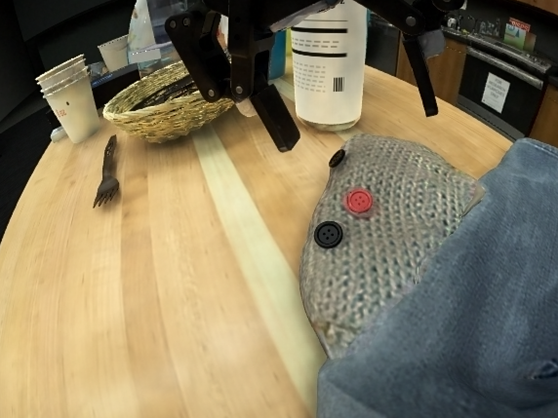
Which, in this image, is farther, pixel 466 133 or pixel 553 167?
pixel 466 133

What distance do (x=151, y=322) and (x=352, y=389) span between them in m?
0.111

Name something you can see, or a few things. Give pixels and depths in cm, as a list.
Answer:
- black fork (110,186): 22.5 cm

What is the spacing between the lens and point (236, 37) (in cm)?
10.8

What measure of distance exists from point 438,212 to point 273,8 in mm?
140

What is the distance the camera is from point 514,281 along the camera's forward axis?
0.103m

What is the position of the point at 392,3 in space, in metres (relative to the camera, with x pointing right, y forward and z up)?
(0.044, 0.077, 0.080)

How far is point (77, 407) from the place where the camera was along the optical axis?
0.091 metres

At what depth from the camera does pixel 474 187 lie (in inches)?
5.69

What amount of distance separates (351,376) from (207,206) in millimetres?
151

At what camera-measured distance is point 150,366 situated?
114mm

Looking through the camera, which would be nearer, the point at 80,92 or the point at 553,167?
the point at 553,167

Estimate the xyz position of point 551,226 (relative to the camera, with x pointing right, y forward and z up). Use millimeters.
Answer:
(188, 118, -14)

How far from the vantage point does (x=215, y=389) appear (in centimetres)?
10.6

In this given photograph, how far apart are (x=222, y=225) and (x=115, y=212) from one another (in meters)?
0.103

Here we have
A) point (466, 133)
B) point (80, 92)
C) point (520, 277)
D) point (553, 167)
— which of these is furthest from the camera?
point (80, 92)

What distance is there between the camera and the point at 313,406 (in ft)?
0.321

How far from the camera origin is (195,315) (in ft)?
0.445
